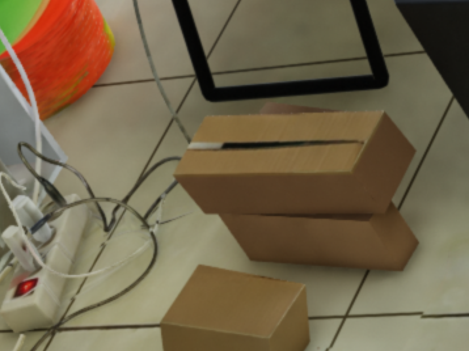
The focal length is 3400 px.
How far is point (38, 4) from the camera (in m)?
4.04
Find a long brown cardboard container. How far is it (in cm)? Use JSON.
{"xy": [376, 155], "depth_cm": 343.3}
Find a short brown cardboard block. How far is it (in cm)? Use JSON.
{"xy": [212, 346], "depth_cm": 347.9}
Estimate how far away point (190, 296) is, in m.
3.54
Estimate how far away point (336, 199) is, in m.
3.46
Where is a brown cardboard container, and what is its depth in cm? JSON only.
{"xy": [304, 244], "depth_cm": 354.0}
